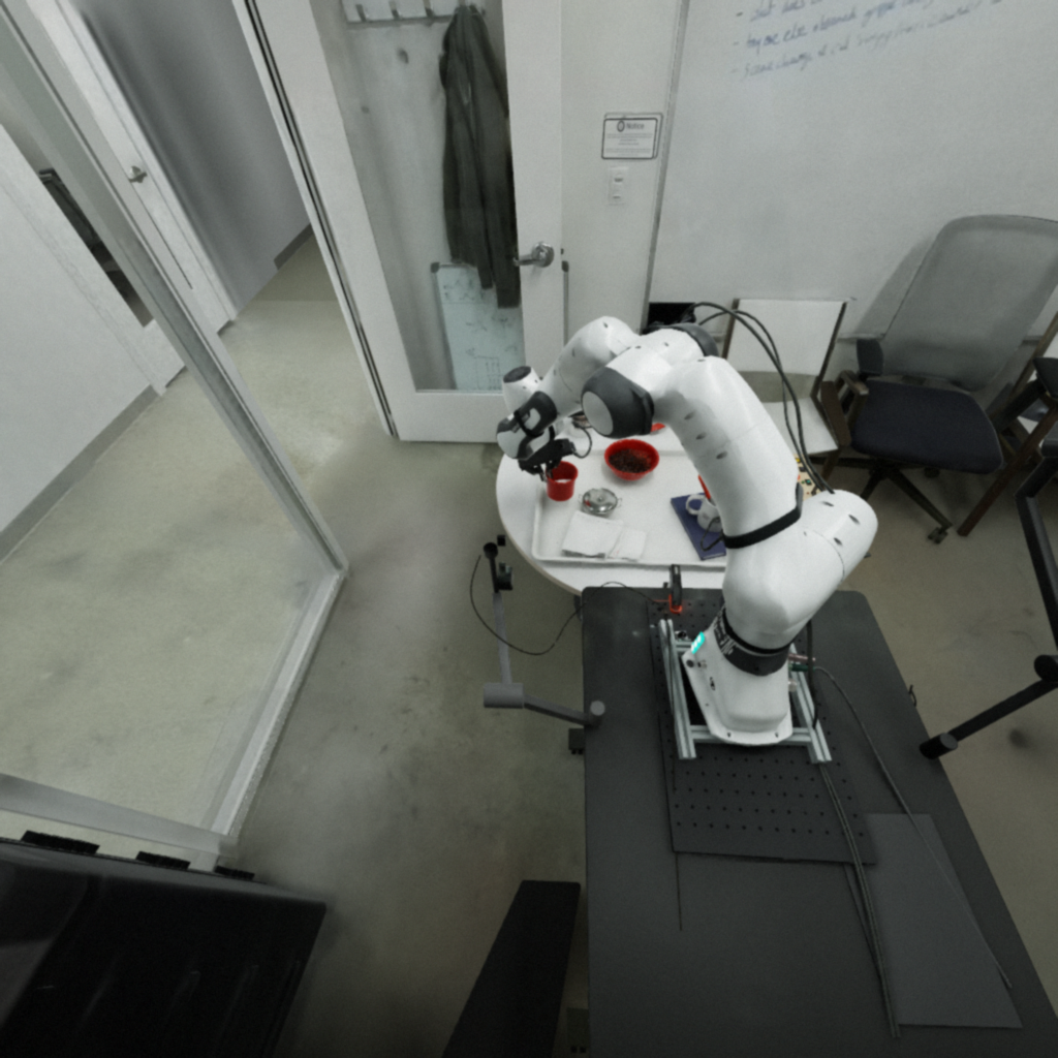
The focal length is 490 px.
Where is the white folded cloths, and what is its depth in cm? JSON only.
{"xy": [589, 538], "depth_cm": 131.8}
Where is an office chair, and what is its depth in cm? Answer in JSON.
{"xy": [977, 309], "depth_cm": 185.9}
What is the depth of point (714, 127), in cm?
168.9
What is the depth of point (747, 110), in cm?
164.5
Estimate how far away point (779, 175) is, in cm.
177.2
